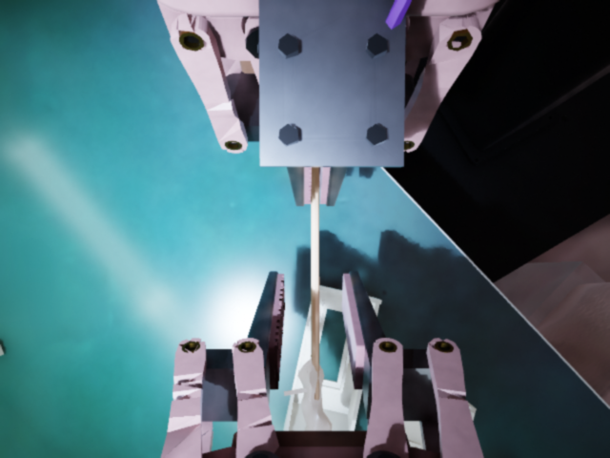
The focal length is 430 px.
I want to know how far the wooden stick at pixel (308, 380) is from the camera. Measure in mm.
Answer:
About 201 mm
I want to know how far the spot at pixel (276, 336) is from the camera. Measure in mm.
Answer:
About 155 mm
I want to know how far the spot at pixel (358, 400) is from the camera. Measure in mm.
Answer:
About 287 mm
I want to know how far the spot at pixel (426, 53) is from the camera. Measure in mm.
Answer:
About 113 mm
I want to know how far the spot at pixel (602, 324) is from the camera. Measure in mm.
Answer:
About 580 mm
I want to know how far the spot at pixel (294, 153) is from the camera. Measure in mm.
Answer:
About 80 mm
